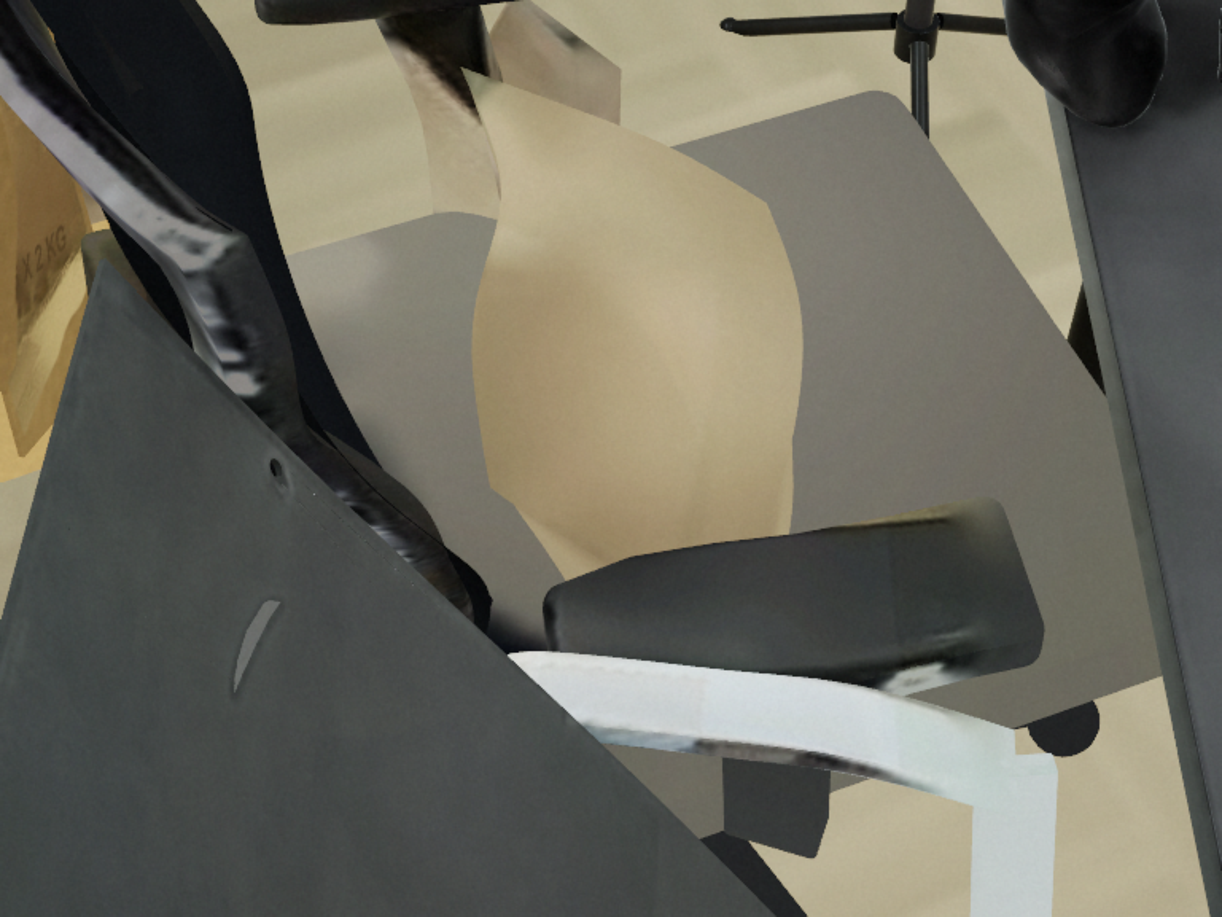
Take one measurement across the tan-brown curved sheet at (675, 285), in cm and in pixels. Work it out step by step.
Actual span ≈ 18.1 cm
Opposite edges: (477, 292), (795, 282)
Span in the image = √((795 − 477)² + (292 − 282)²) = 318 px
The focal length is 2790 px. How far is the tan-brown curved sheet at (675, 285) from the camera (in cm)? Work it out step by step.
Distance from the camera = focal length × actual span / span in the image = 2790 × 18.1 / 318 = 158.8 cm
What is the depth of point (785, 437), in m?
1.52
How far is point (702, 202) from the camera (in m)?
1.61
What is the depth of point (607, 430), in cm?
151.4
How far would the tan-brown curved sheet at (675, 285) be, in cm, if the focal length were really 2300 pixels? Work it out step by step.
Distance from the camera = focal length × actual span / span in the image = 2300 × 18.1 / 318 = 130.9 cm
